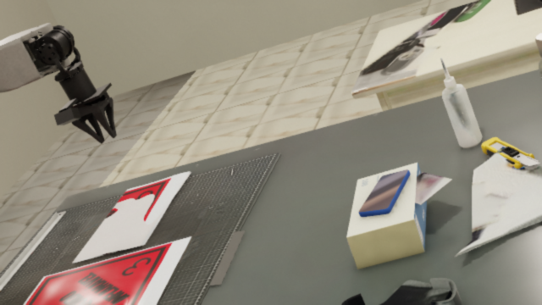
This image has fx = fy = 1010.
I'm trying to figure out if the phone at pixel (x=387, y=188) or the hazard label sheet at pixel (x=127, y=219) is closer to the camera. Which?
Answer:
phone
So how far is the phone at pixel (x=387, y=188) from the white paper sheet at pixel (x=509, y=210) in metres? No need to be exact. Digits only.
Answer:
0.2
Is the white paper sheet at pixel (x=509, y=210) in excess of 3 m from the lens? Return a boolean.
Answer:
False
